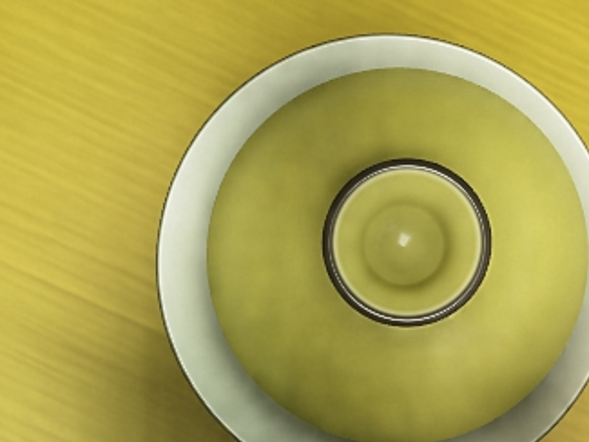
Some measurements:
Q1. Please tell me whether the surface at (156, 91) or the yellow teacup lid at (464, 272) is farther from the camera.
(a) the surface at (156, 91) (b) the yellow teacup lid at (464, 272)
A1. a

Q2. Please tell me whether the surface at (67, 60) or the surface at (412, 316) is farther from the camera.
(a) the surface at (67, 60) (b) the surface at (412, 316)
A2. a

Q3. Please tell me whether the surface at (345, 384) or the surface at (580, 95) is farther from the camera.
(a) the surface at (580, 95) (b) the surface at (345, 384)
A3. a

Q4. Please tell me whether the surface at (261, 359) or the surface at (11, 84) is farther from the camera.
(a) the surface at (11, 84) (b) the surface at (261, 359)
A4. a

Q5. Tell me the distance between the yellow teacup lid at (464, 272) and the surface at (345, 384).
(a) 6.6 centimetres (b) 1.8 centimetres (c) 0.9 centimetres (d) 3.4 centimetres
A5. d

